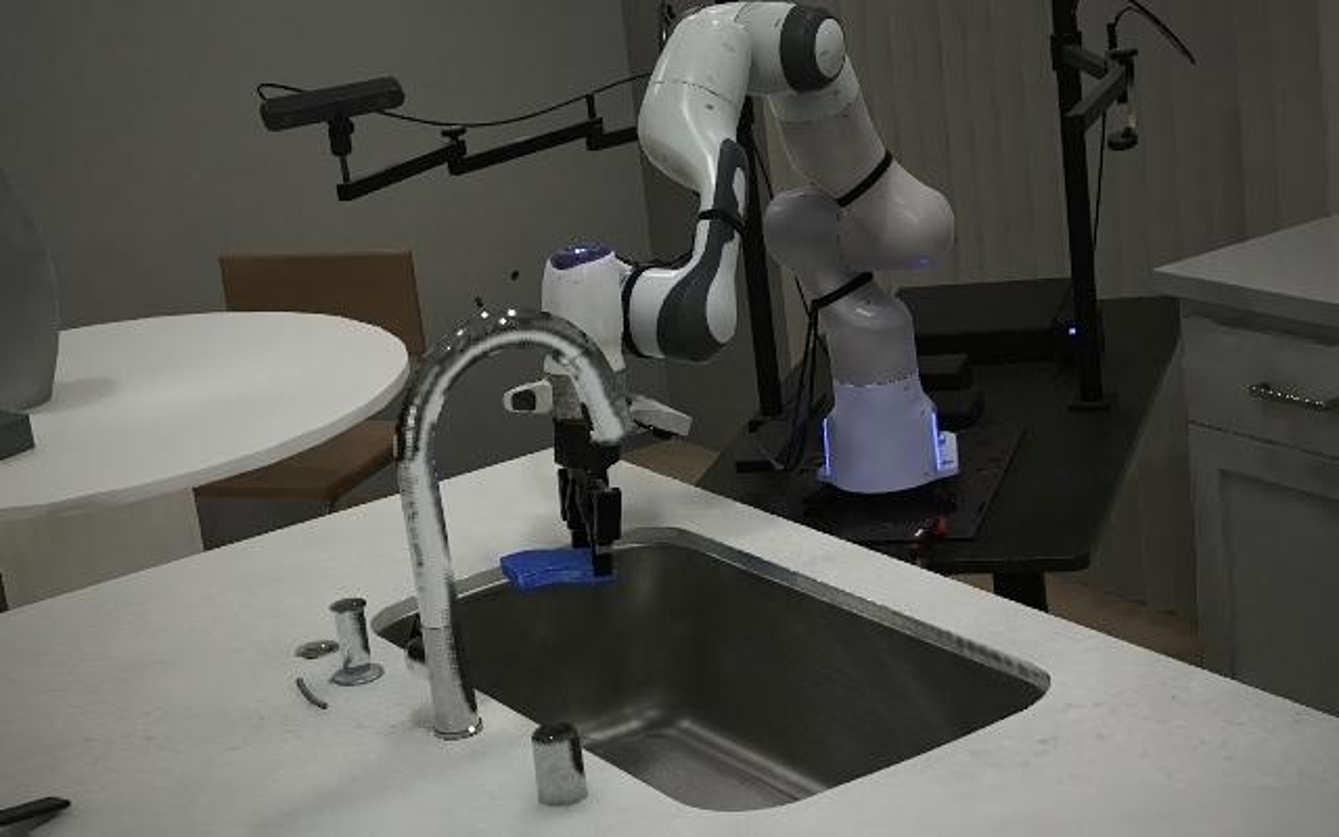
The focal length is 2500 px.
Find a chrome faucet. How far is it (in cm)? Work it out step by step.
Pixel: (455, 691)
Endpoints: (431, 627), (454, 738)
Apparent size = √((454 - 431)² + (738 - 627)²) = 113 px
Real size ≈ 11.2 cm
Distance from the camera = focal length × real size / apparent size = 2500 × 11.2 / 113 = 247.8 cm
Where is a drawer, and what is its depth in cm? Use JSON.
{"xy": [1235, 386], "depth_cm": 371.8}
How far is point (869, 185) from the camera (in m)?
3.063
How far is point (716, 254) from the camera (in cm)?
270.5
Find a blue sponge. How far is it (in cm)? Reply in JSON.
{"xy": [576, 566], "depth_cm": 270.2}
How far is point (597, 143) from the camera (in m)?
3.433
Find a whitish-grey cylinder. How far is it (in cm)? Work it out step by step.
Pixel: (555, 777)
Endpoints: (552, 724), (564, 805)
Apparent size = √((564 - 552)² + (805 - 724)²) = 82 px
Real size ≈ 7.2 cm
Distance from the camera = focal length × real size / apparent size = 2500 × 7.2 / 82 = 219.5 cm
